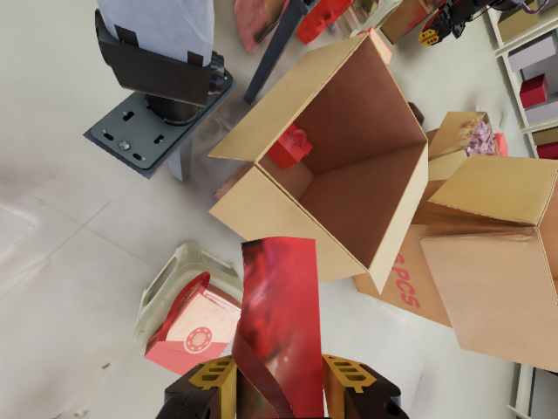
Distance from the end of the fingers to the low stool at (174, 281), please. (in mm) Answer in JSON.
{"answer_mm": 384}
